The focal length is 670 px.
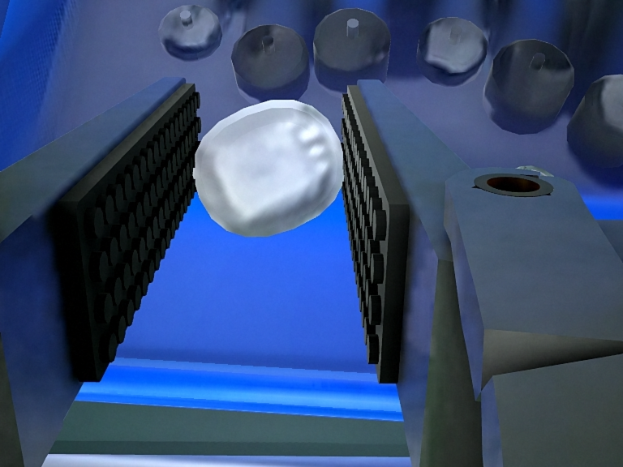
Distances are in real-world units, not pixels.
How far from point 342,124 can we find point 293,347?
0.102m

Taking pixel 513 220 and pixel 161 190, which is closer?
pixel 513 220

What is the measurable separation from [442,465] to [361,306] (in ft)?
0.094

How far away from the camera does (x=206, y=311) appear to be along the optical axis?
21.6 centimetres

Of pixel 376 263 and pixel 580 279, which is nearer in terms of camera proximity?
pixel 580 279

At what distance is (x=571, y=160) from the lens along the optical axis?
0.779 ft

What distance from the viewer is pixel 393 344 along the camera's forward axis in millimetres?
69

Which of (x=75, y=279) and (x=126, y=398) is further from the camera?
(x=126, y=398)

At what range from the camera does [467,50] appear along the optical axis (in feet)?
0.798

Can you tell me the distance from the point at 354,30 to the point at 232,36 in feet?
0.177

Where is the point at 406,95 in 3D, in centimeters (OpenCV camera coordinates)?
(3.5, -5.1, 24.8)

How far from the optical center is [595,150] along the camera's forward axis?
0.229 m

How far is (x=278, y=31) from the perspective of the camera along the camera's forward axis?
0.788 ft

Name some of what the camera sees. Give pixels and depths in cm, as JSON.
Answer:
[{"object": "whitish rounded disc", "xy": [293, 179], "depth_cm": 13.7}]

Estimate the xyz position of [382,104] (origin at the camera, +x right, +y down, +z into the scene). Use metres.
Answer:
(0.011, -0.020, 0.107)

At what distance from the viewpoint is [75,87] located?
0.815 ft

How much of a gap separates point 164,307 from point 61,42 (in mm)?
108

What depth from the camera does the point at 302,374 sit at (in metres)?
0.180
